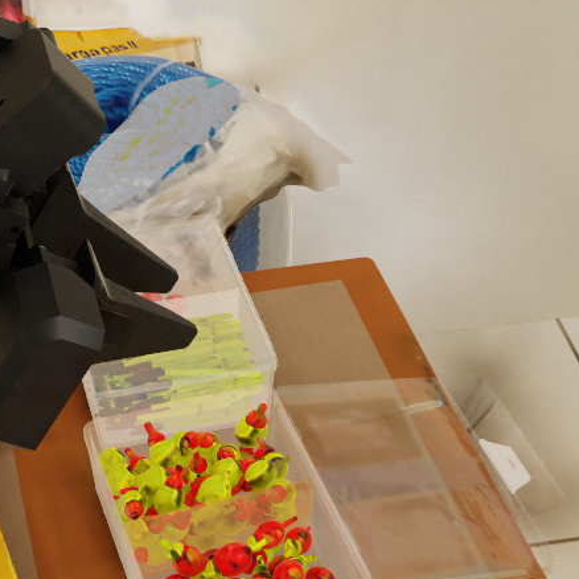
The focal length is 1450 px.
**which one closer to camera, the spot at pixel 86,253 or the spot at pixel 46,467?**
spot at pixel 86,253

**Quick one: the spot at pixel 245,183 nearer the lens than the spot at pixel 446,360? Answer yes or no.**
yes

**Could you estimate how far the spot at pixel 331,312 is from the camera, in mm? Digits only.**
789

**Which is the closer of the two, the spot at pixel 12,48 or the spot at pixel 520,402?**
spot at pixel 12,48

